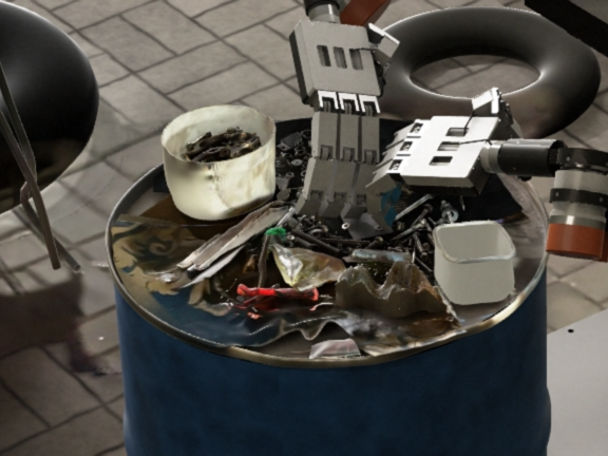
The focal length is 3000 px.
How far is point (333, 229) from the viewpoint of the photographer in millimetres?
4027

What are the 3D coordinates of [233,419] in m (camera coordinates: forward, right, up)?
(3.847, -0.090, -0.246)

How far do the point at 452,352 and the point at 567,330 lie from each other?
0.923 meters

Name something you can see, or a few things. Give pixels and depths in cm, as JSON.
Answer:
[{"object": "white bucket", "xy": [239, 175], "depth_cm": 400.0}, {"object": "red tube", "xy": [283, 293], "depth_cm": 385.2}, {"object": "white plastic container", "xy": [473, 254], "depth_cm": 391.1}, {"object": "mottled narrow strip", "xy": [262, 272], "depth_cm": 392.0}]

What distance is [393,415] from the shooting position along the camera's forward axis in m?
3.820

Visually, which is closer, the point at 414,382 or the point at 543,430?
the point at 414,382

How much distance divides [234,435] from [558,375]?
887 millimetres

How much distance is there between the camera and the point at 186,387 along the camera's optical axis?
3869mm

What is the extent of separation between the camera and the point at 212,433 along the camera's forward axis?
3879 mm

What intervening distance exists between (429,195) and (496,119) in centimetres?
27.0

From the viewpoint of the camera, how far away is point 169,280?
3919 mm

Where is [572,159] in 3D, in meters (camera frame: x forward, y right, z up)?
(3.685, 0.329, 0.083)

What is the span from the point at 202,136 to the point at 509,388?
56.1 centimetres

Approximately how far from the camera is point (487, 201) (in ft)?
13.318

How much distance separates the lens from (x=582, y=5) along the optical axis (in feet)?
13.393

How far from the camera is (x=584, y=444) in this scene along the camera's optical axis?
445.1 cm
